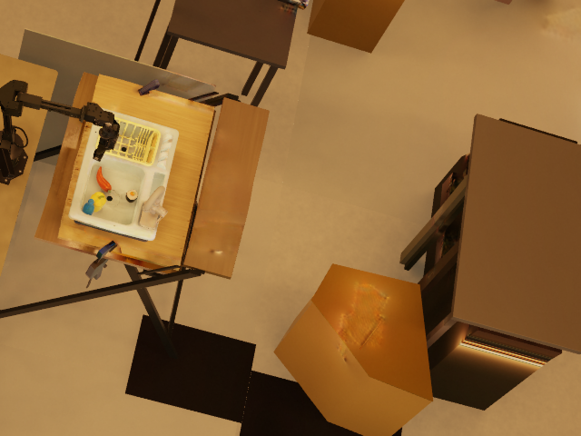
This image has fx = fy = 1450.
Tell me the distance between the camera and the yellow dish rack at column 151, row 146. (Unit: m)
From the viewpoint of this photo, the yellow dish rack at column 151, row 146 is 4.45 m away.
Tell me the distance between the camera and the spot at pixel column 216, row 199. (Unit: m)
From the viewpoint of this photo, the spot at pixel column 216, row 199 is 4.45 m away.
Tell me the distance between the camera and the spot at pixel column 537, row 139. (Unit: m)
From the viewpoint of this photo, the spot at pixel column 537, row 139 is 5.05 m away.
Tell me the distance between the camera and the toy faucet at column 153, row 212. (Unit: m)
From the viewpoint of this photo, the toy faucet at column 153, row 212 is 4.34 m away.
